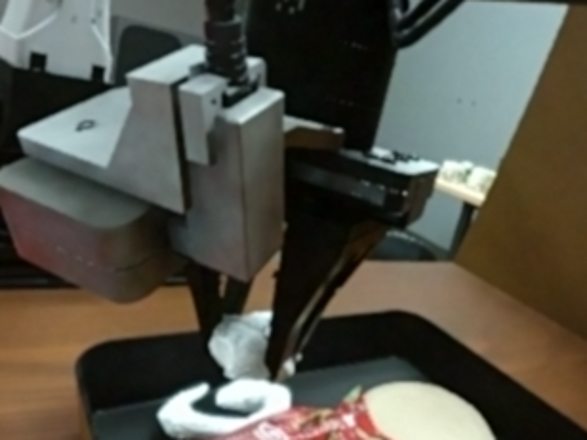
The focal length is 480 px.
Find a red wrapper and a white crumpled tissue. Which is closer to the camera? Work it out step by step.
Red wrapper: pixel (349, 429), depth ~ 27.9 cm
White crumpled tissue: pixel (246, 359), depth ~ 18.9 cm
Depths: 18.9 < 27.9
Closer: white crumpled tissue
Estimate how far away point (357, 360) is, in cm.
38.8
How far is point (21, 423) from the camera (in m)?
0.258
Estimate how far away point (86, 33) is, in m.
0.334
